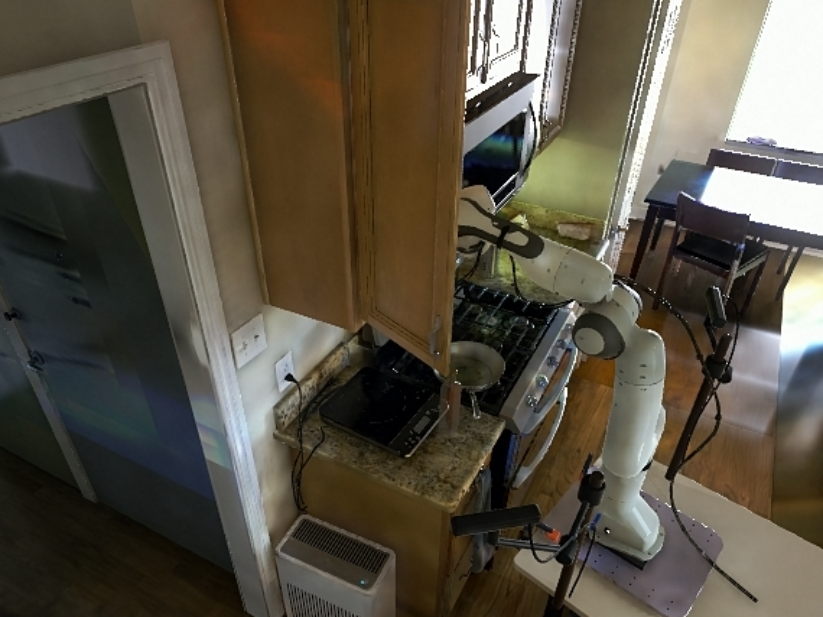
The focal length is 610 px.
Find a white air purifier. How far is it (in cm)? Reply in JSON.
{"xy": [348, 591], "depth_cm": 202.8}
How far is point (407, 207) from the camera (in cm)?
133.0
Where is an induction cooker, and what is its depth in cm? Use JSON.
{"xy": [358, 415], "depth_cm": 200.1}
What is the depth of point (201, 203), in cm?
141.4
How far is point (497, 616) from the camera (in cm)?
246.9
